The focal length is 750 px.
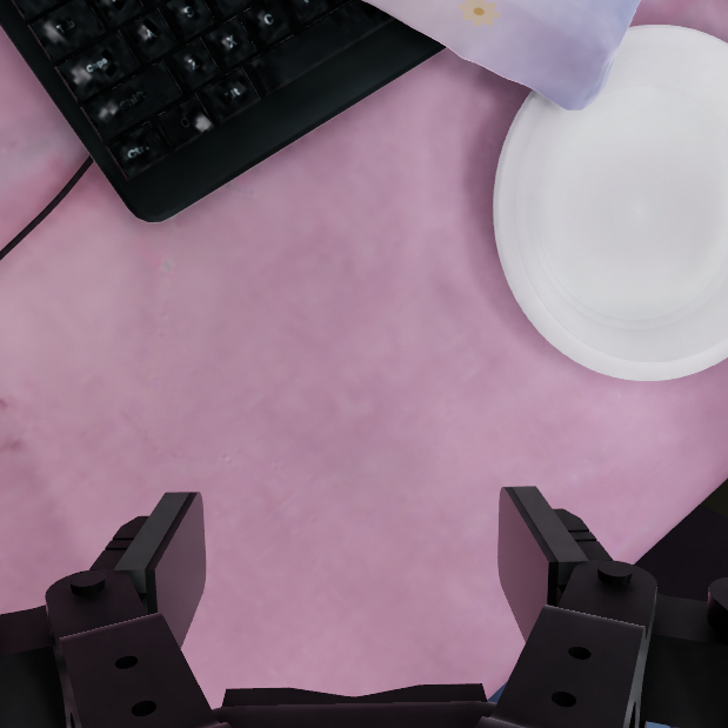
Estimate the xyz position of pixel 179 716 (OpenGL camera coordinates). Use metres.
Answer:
(-0.018, -0.035, -0.075)

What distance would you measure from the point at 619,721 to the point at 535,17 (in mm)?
296

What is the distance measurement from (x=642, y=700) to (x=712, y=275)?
354 millimetres

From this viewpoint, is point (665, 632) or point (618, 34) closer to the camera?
point (665, 632)

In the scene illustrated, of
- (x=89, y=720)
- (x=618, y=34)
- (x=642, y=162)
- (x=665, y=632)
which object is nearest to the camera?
(x=89, y=720)

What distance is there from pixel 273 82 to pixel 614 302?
211 millimetres

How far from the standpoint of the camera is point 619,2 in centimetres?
30.6

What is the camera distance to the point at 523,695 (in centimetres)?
7.7

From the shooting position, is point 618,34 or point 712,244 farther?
point 712,244

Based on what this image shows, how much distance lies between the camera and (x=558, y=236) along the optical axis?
0.39 metres

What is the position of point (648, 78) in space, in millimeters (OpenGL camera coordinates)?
(147, 148, -385)

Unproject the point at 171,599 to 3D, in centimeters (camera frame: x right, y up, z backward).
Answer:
(-3.3, -4.0, -12.8)

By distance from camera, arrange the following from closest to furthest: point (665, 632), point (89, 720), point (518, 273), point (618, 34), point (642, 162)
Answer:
1. point (89, 720)
2. point (665, 632)
3. point (618, 34)
4. point (518, 273)
5. point (642, 162)

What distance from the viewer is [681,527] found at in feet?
2.06

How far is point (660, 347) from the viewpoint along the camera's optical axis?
1.304ft

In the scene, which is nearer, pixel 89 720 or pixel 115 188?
pixel 89 720

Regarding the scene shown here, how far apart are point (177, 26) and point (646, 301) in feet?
0.90

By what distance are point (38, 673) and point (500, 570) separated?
0.09 meters

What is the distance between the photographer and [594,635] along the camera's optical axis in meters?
0.09

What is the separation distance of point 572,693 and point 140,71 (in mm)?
322

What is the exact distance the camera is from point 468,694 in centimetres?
8.9

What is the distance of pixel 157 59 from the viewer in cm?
32.9

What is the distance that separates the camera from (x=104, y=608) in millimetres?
105
